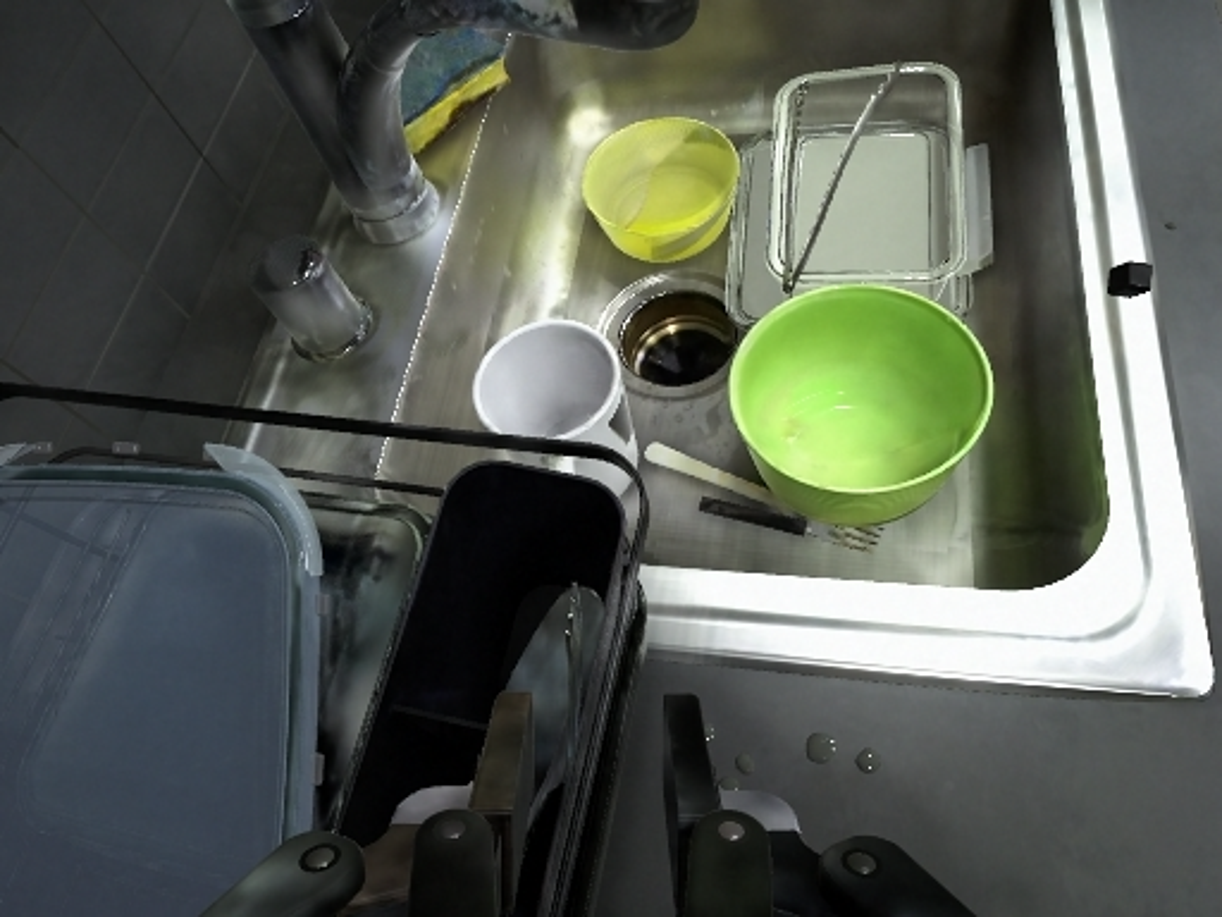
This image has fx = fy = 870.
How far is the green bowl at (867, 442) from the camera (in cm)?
50.8
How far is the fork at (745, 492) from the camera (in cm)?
55.8
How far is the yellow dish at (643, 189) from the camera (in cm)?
67.0
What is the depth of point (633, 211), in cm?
70.0
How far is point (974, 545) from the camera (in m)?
0.520
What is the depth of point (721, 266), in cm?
66.8
